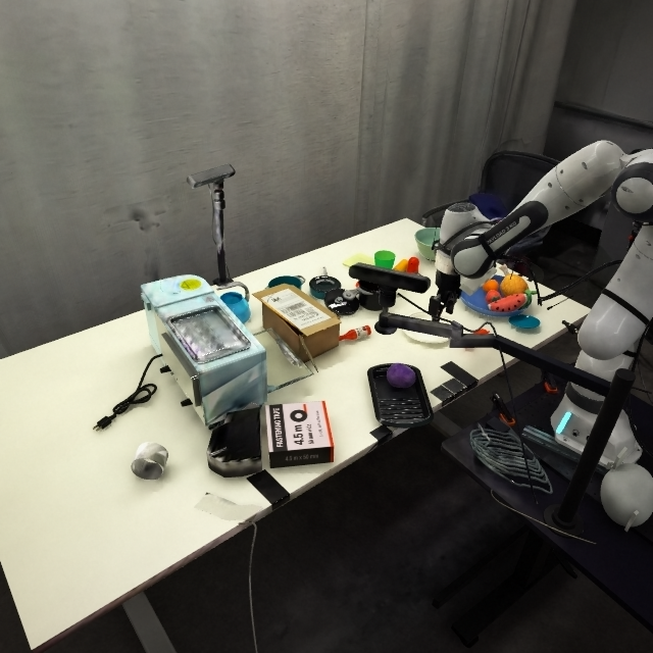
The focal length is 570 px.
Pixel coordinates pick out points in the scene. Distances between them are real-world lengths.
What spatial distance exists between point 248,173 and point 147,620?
5.180ft

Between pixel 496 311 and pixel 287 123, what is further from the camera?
pixel 287 123

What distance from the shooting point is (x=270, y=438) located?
136.3 centimetres

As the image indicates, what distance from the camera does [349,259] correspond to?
2189 millimetres

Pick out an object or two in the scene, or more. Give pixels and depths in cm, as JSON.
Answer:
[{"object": "watermelon slice plush toy", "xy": [513, 303], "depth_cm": 187.2}, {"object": "brown cardboard box", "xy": [295, 306], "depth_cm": 172.0}, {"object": "light blue toaster oven", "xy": [273, 367], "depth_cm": 158.9}]

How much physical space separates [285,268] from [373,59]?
0.95 m

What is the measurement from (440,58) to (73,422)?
213.0 centimetres

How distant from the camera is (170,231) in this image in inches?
82.74

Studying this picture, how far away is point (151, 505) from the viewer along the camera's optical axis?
1270 mm

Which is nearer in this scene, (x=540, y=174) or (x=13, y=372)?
(x=13, y=372)

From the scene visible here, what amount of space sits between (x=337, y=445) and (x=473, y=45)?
2129 millimetres

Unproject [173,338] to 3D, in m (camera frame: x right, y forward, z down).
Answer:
(-0.386, 1.438, 0.030)

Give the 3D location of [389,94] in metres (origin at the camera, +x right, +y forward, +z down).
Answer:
(0.270, 2.443, -0.999)

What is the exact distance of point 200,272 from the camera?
2280 millimetres

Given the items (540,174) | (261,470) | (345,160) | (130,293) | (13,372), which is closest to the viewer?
(261,470)

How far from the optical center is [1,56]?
60.64 inches

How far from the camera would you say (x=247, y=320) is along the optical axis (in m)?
1.85

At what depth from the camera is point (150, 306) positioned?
5.181 ft
